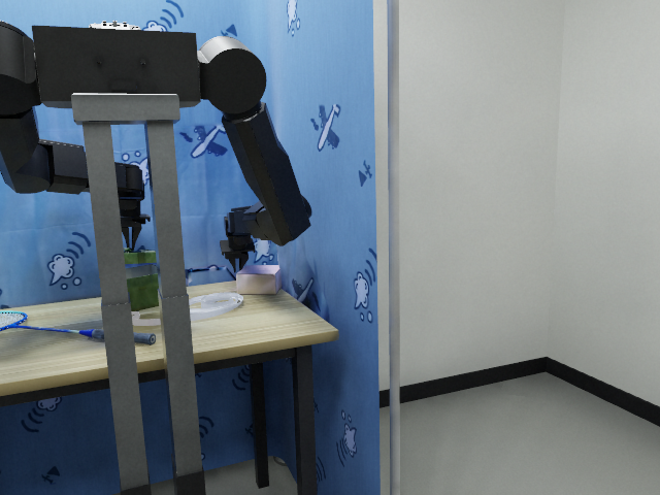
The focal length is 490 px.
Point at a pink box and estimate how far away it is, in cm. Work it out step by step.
Pixel: (249, 276)
Edge pixels: (236, 279), (281, 279)
Size in the image = 281 - 236 = 45 px
Actual size ≈ 14.0 cm
Distance = focal length × actual size / size in the image = 490 × 14.0 / 45 = 152.4 cm
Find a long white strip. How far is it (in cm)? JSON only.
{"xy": [208, 306], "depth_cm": 134.8}
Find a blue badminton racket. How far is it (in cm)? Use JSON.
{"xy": [99, 335], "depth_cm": 113.3}
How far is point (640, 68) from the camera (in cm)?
195.6
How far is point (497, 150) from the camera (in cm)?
225.5
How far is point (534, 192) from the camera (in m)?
2.362
